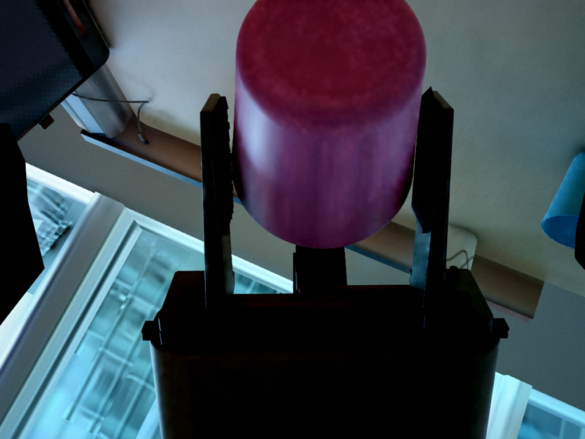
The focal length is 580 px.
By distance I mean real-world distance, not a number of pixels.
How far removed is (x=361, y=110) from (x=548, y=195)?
1.947 ft

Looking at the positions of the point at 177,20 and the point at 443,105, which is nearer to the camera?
the point at 443,105

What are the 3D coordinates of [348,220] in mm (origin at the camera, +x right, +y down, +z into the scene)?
(20, 0, 206)

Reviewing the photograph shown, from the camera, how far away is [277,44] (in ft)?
0.523

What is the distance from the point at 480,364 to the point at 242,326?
0.323ft

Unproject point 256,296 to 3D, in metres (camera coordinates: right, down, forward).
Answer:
(-0.017, 0.036, 0.267)

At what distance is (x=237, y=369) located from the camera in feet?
0.768

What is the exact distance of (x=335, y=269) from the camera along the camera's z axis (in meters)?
0.274

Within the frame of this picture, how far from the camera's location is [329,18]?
16.2 cm

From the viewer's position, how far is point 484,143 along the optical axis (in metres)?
0.635

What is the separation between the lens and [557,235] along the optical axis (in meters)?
0.585

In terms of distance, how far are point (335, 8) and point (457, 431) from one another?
0.182 m

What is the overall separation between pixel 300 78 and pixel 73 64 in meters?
0.705

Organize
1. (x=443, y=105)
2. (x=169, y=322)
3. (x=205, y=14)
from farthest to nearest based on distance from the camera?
(x=205, y=14)
(x=169, y=322)
(x=443, y=105)

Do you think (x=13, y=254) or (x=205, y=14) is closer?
(x=13, y=254)

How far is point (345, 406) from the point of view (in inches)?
9.51

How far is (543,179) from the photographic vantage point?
0.650m
